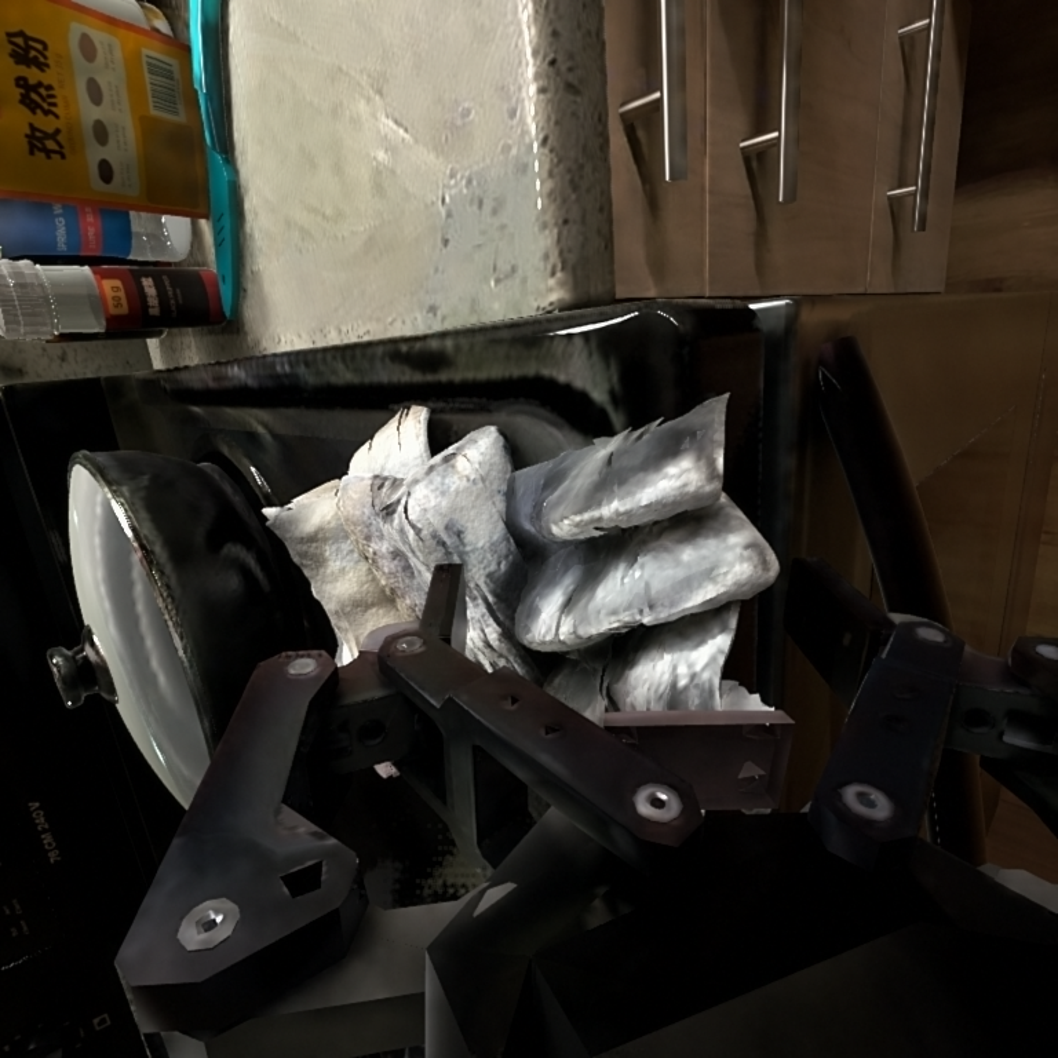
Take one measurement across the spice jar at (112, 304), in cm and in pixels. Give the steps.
Physical span: about 4.4 cm
Opposite edges: (111, 331), (114, 266)
Span in the image = sqrt((114 - 111)^2 + (331 - 266)^2) = 65 px
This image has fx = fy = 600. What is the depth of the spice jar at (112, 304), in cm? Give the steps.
Depth = focal length * physical span / span in the image = 600 * 4.4 / 65 = 40.6 cm
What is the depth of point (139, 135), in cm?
39.9
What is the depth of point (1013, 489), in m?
0.572
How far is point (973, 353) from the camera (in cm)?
35.7
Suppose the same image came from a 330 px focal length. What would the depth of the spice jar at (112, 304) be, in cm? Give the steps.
Depth = focal length * physical span / span in the image = 330 * 4.4 / 65 = 22.3 cm
